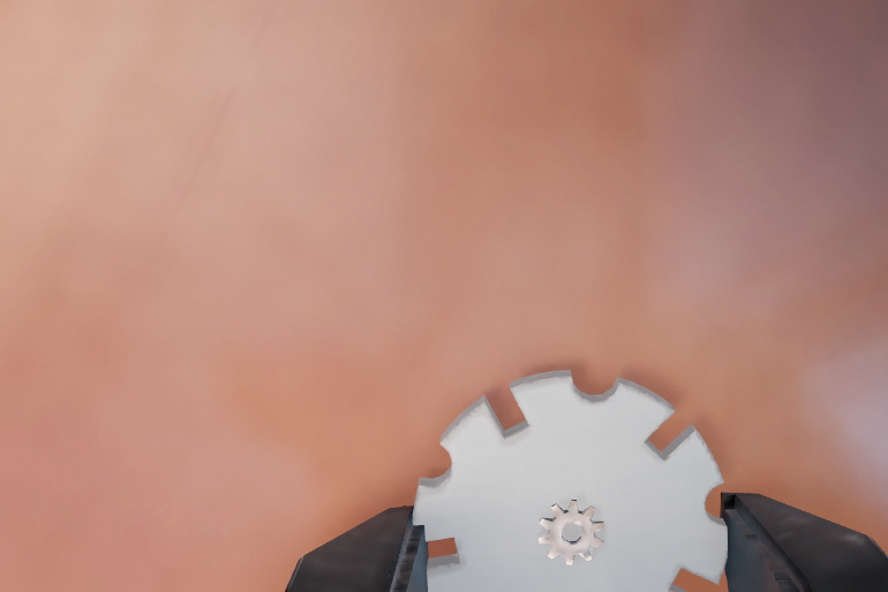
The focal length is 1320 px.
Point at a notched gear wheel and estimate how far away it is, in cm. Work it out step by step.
Position in the image: (514, 516)
Opposite edges: (415, 495), (707, 495)
Apparent size = 707 − 415 = 292 px
Physical size ≈ 2.6 cm
Depth = focal length × physical size / apparent size = 1320 × 2.6 / 292 = 11.8 cm
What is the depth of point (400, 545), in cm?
10.6
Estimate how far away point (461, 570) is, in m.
0.118
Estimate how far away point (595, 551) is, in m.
0.118
